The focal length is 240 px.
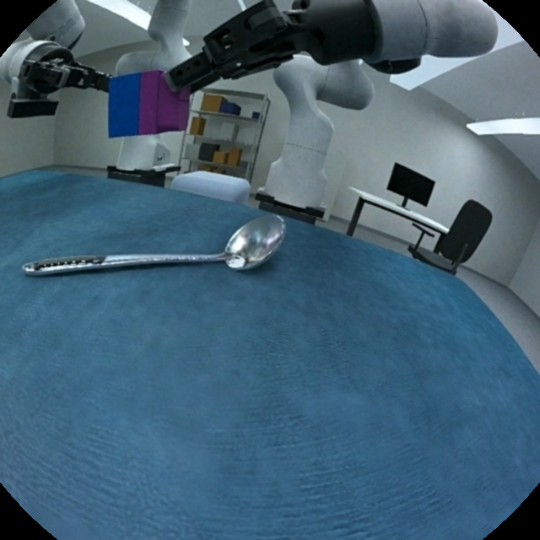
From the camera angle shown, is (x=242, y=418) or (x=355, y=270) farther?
(x=355, y=270)

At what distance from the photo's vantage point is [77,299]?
5.52 inches

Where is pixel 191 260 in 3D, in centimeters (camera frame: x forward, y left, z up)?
(22.2, 7.7, 0.9)

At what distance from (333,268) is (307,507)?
26.7cm

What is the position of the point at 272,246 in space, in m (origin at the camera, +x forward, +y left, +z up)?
(0.256, -0.002, 0.025)

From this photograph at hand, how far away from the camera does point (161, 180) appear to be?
68.3 cm

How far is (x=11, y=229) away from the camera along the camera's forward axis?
0.594ft

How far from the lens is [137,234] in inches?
10.14

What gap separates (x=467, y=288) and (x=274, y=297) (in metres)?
0.474

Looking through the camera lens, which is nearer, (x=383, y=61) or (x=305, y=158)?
(x=383, y=61)

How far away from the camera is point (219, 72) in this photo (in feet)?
0.534

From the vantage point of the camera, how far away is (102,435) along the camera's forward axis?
7.3 cm

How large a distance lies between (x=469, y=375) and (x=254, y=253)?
0.274 m

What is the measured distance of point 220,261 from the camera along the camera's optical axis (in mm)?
249

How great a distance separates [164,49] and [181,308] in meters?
0.723

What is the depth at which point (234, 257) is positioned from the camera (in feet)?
0.859
